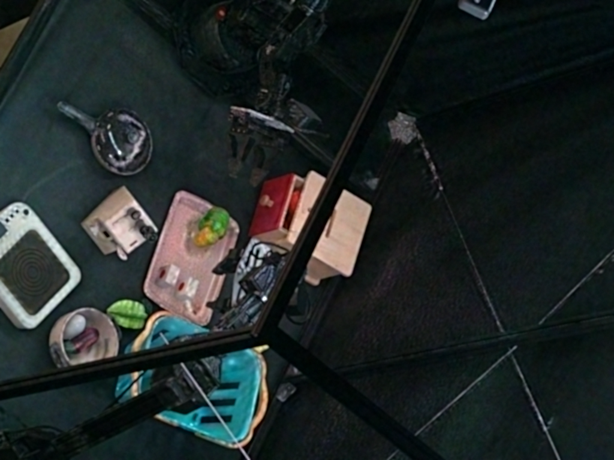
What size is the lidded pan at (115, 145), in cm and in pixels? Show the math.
True span ≈ 11.8 cm
Edge pixels: (122, 107), (122, 173)
Span in the image = 173 - 107 = 66 px
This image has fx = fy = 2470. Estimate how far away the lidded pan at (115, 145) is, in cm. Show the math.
Depth = focal length × true span / span in the image = 2470 × 11.8 / 66 = 441.6 cm
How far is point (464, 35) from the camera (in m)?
4.44
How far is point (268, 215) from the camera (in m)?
4.48
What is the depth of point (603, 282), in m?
3.93
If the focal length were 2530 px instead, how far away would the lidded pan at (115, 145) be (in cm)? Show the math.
Depth = focal length × true span / span in the image = 2530 × 11.8 / 66 = 452.3 cm
